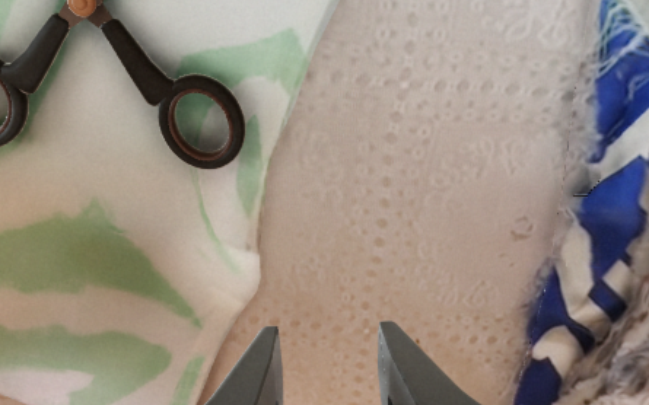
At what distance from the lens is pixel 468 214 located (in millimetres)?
255

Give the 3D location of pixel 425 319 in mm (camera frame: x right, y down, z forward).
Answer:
(48, 58, 279)

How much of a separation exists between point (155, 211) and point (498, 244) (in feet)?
0.50

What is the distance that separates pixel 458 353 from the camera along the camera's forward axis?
0.29 meters

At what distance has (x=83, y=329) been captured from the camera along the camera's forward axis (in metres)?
0.27

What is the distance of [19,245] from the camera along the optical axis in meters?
0.25

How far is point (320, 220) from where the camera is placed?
0.25 meters

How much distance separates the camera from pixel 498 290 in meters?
0.27

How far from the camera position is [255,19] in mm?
215

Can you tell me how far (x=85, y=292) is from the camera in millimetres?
262

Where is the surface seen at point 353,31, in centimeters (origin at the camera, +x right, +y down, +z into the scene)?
(1.0, -6.2, 22.0)

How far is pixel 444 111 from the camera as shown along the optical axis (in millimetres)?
235

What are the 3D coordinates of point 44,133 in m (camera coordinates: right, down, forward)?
(-0.114, -0.027, 0.228)

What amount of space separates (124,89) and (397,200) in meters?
0.12

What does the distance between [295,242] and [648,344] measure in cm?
15.9
